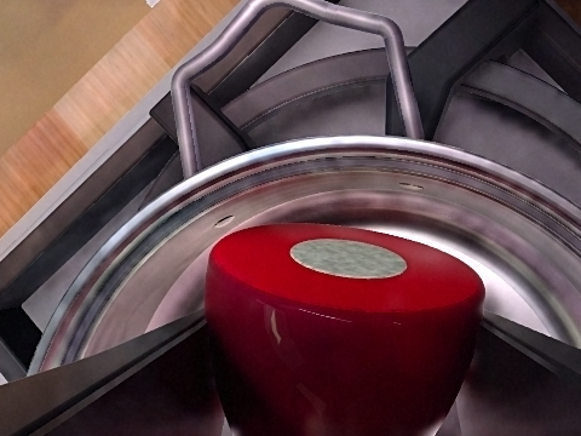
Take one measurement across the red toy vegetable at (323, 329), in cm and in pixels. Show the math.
Actual span ≈ 3.5 cm
Edge pixels: (208, 329), (477, 329)
Span in pixels = 477 − 208 = 269 px
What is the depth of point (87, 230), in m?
0.139
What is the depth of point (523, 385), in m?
0.066
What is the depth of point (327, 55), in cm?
13.8
